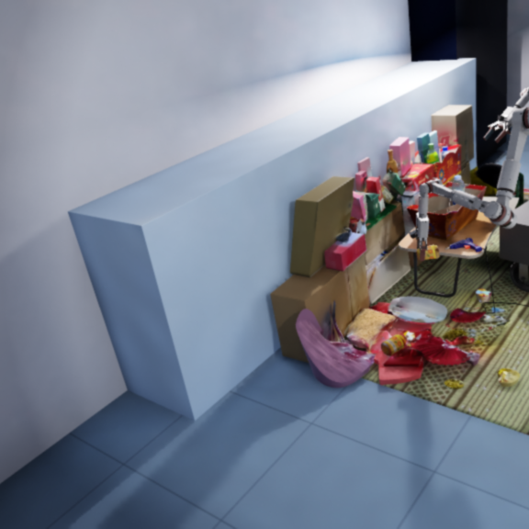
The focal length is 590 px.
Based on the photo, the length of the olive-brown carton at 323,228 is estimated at 0.40 m.
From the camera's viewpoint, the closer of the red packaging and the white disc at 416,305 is the red packaging.
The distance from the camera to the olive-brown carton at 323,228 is 2.54 m.
